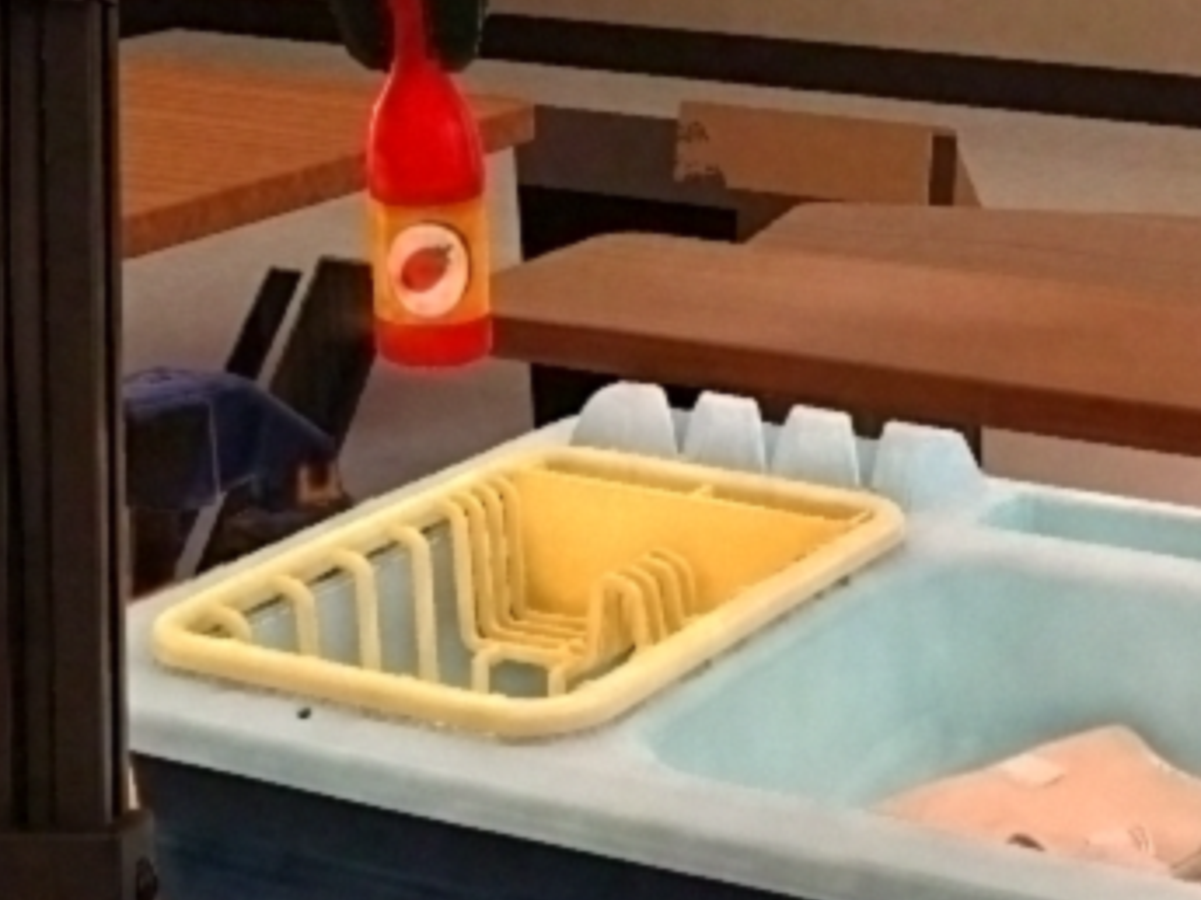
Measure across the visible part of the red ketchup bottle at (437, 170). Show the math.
Real span ≈ 3.2 cm
Endpoints: (367, 173), (485, 168)
Span in the image = √((485 − 367)² + (173 − 168)²) = 118 px
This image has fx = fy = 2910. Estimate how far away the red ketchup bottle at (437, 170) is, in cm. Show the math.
Depth = focal length × real span ÷ span in the image = 2910 × 3.2 ÷ 118 = 78.9 cm
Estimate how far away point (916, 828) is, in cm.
63.7
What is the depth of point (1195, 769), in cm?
79.3
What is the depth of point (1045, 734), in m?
0.811
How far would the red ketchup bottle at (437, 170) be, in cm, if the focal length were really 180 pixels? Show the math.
Depth = focal length × real span ÷ span in the image = 180 × 3.2 ÷ 118 = 4.9 cm
